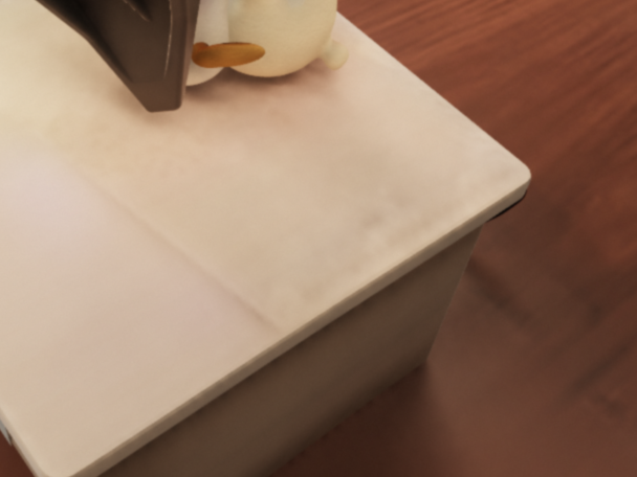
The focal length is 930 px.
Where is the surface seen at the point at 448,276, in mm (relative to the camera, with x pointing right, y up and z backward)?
(41, -12, -293)

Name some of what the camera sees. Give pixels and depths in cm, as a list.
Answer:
- cream plush dog [291,32]: 25.7 cm

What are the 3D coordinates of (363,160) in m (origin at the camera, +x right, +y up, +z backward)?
(0.012, 0.022, -0.260)

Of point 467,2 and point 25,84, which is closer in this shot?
point 25,84

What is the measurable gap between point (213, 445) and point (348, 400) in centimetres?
6.9

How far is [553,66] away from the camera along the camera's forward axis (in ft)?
1.505

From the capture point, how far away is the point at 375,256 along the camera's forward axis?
0.240m

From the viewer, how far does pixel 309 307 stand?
0.748 feet

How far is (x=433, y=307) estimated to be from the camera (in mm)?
304

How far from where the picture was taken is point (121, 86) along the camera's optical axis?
267mm

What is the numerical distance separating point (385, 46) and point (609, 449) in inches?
8.58

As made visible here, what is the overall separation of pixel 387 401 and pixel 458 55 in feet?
0.644

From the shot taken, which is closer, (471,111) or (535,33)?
(471,111)

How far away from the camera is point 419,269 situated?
26.9 centimetres

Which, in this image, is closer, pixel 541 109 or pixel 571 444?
pixel 571 444

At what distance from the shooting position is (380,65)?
0.286 metres

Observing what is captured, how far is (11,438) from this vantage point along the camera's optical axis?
0.302m

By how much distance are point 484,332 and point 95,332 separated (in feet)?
0.599
